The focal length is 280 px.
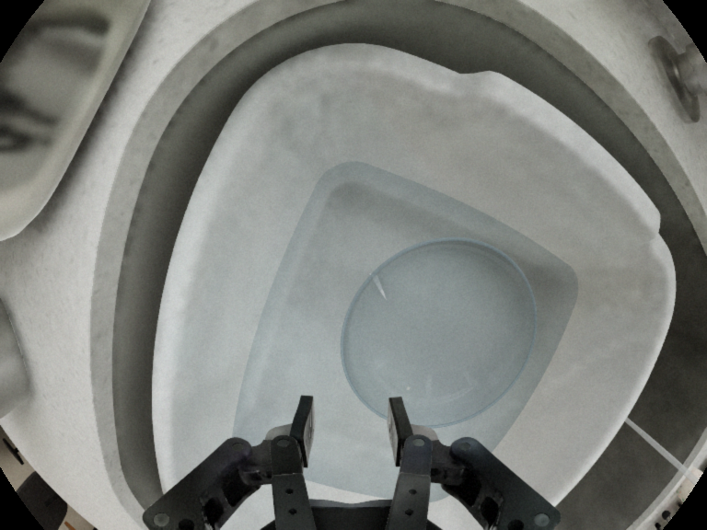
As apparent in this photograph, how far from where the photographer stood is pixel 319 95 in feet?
0.34

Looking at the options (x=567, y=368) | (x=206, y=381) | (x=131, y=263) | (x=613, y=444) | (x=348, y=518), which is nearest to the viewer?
(x=348, y=518)

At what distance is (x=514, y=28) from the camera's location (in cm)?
7.1

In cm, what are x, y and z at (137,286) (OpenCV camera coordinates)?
(-9.8, 1.0, 10.1)

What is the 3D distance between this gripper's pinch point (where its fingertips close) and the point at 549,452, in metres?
0.20

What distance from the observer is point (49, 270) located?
2.73 inches

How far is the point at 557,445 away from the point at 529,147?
24.2 cm

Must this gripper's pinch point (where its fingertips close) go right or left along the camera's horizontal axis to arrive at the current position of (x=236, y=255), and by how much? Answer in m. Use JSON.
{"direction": "left", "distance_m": 0.058}

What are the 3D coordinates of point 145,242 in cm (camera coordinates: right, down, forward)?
(-9.0, -1.0, 9.8)

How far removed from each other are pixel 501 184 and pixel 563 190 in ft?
0.13

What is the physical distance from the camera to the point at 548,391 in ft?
0.67

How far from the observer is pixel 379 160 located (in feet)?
0.60

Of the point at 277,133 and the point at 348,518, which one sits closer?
the point at 348,518

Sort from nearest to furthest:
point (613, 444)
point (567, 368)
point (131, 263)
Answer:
point (131, 263) < point (567, 368) < point (613, 444)

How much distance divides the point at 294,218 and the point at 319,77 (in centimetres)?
10.6

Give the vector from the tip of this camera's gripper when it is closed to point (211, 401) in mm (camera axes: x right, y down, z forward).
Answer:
(-100, 16, 20)

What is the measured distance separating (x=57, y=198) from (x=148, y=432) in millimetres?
168

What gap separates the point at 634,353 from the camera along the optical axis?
12.8 cm

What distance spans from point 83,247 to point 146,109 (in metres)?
0.05

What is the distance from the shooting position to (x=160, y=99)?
67 millimetres

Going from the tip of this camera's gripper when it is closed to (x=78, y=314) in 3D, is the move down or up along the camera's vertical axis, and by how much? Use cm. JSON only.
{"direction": "up", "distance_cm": 6.2}

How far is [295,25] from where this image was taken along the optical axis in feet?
0.26

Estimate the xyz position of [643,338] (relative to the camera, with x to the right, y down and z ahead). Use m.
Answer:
(0.217, 0.055, 0.124)

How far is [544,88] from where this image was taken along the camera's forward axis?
9.6 centimetres

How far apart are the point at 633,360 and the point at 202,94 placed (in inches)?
12.08

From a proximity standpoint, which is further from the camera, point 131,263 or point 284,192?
point 284,192
